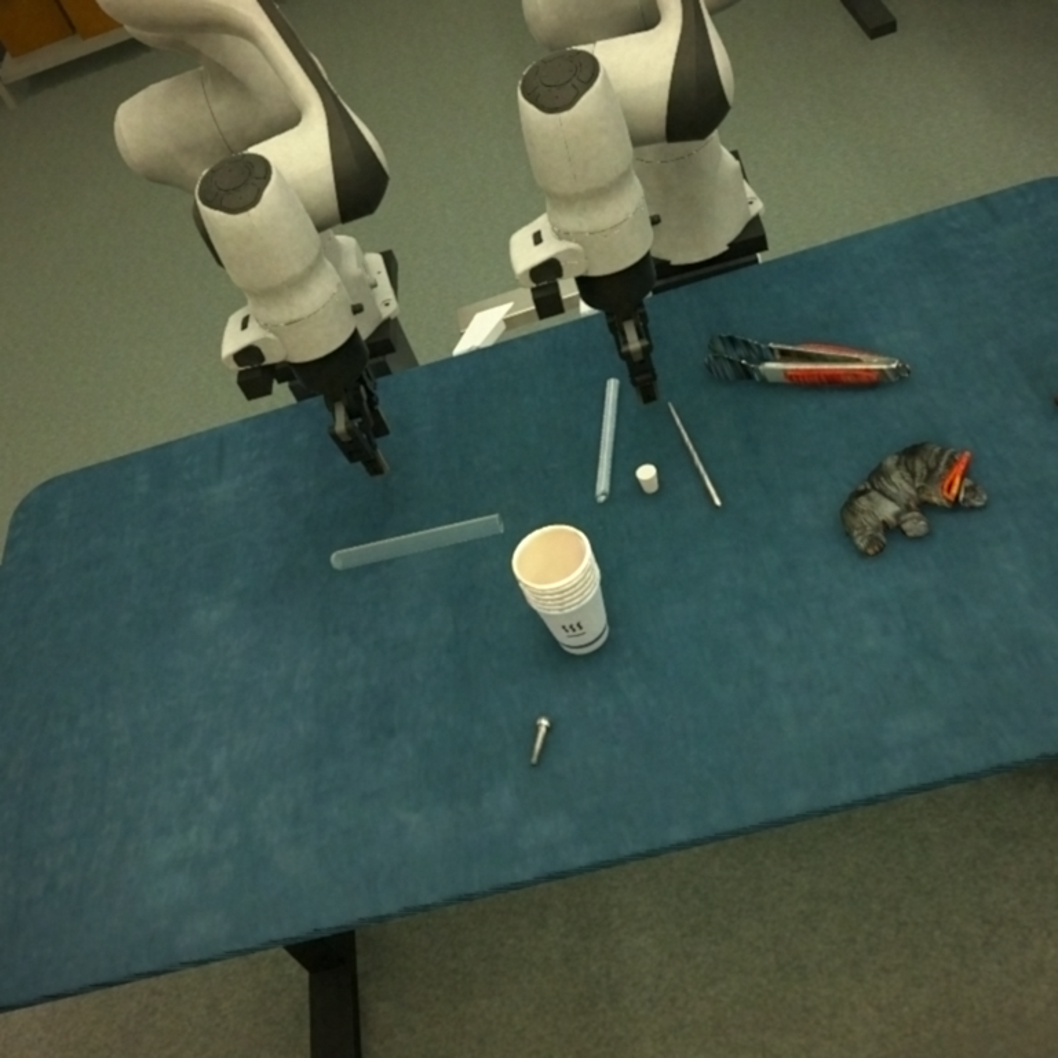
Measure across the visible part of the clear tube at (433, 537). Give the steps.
True size: about 20.2 cm
Endpoints: (330, 562), (502, 522)
Size in pixels = sqrt((502 - 330)^2 + (562 - 522)^2) = 177 px
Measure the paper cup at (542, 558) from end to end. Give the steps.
True size: about 7.3 cm
Endpoints: (514, 558), (588, 558)
Size in pixels = 588 - 514 = 74 px
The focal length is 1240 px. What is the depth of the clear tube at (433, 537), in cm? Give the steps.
Depth = focal length * true size / size in pixels = 1240 * 20.2 / 177 = 141.5 cm
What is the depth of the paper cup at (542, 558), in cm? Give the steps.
Depth = focal length * true size / size in pixels = 1240 * 7.3 / 74 = 122.3 cm
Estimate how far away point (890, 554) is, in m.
1.207
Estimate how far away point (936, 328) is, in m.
1.391
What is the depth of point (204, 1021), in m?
1.918
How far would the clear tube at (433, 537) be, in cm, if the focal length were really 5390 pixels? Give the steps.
Depth = focal length * true size / size in pixels = 5390 * 20.2 / 177 = 615.1 cm
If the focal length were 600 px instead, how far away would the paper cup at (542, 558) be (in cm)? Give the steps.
Depth = focal length * true size / size in pixels = 600 * 7.3 / 74 = 59.2 cm
